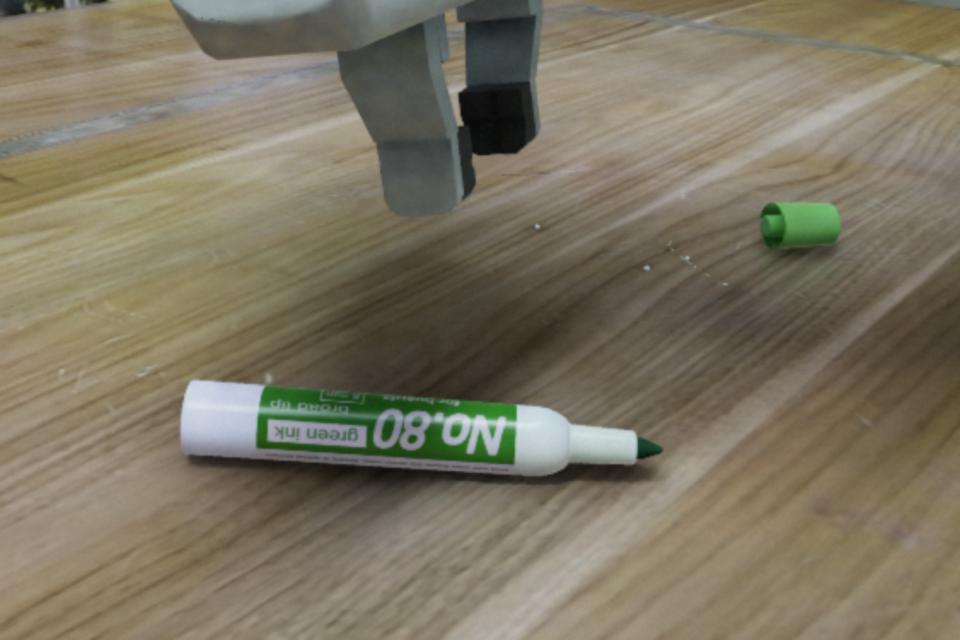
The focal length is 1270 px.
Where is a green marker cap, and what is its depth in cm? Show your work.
Position in the image: (812, 229)
Endpoints: (760, 226), (840, 226)
Apparent size = 840 - 760 = 80 px
Physical size ≈ 2.9 cm
Depth = focal length * physical size / apparent size = 1270 * 2.9 / 80 = 46.0 cm
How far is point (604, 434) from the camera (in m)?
0.310
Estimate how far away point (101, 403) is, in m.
0.345
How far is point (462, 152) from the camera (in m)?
0.291
